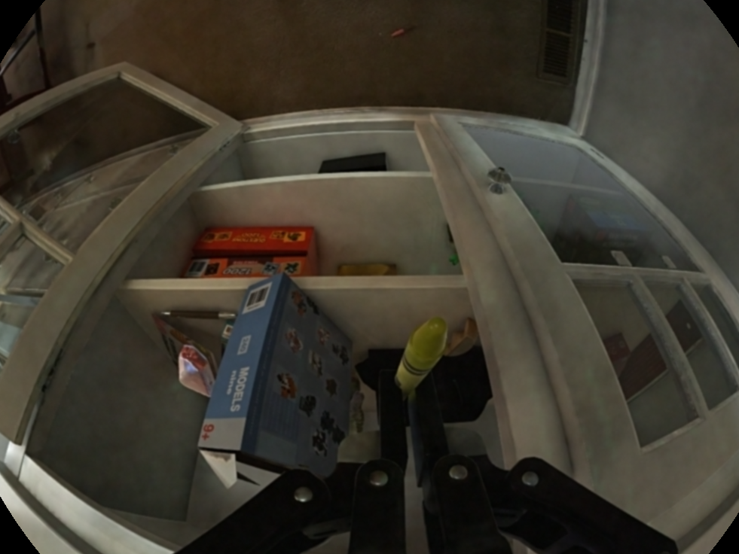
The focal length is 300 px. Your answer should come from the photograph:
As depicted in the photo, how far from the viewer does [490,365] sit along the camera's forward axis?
9.47 inches

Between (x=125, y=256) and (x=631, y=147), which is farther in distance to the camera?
(x=631, y=147)

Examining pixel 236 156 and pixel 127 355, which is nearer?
pixel 127 355

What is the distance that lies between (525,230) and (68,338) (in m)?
0.605

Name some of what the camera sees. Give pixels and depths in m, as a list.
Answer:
- pen (171,313): 0.366 m
- light wooden block (464,338): 0.358 m
- red game box (238,235): 0.598 m
- glass cabinet door (627,395): 0.173 m
- yellow crayon (430,345): 0.053 m
- blue box (266,402): 0.223 m

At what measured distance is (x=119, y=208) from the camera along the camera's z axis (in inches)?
14.01

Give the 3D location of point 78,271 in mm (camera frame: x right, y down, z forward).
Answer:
(-394, -9, 267)

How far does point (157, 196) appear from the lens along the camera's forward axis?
420 mm

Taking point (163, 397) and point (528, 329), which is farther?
point (163, 397)

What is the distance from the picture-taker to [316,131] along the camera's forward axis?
763 millimetres

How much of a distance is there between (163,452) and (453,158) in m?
0.806

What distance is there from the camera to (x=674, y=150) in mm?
381

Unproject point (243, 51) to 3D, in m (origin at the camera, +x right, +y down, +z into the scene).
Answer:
(-0.375, -0.668, 0.651)

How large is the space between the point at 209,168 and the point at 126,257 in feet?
1.079

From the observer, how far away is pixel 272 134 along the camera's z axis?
76.5 cm

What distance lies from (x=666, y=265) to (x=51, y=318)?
33.43 inches

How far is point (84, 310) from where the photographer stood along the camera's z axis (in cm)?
27.8

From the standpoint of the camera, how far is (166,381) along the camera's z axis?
0.474m
